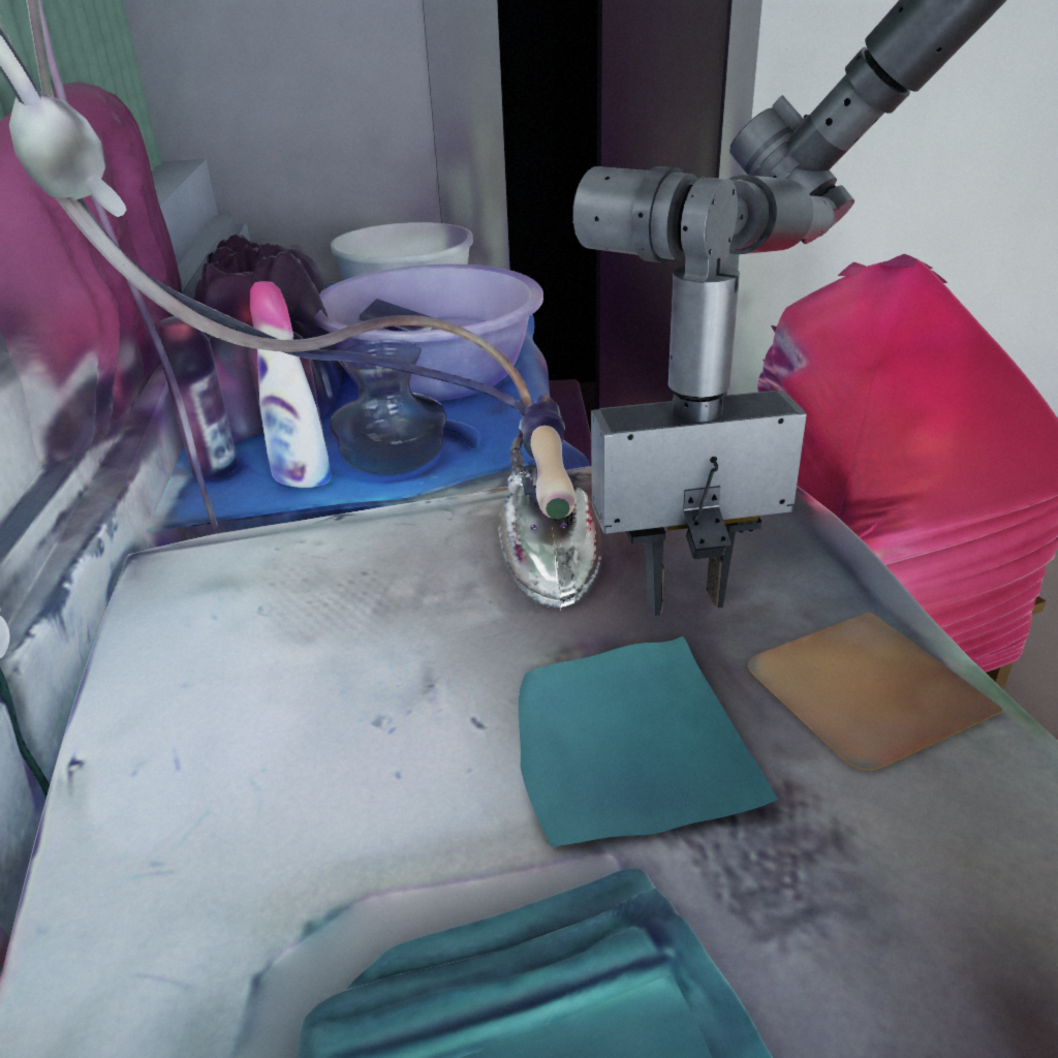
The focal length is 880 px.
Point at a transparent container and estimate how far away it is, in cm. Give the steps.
Position in the image: (378, 446)
Edge pixels: (333, 413), (442, 430)
Span in pixels = √((442 − 333)² + (430 − 413)²) = 110 px
Physical span ≈ 15.0 cm
Distance from the camera = focal length × physical span / span in pixels = 880 × 15.0 / 110 = 120.0 cm
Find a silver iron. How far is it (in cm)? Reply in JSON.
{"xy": [540, 541], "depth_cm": 91.3}
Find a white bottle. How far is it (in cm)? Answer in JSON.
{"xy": [292, 468], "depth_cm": 115.1}
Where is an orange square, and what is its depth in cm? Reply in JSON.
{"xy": [862, 719], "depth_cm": 73.3}
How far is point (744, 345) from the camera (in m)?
2.53
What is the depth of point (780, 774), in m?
0.69
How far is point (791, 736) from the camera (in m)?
0.72
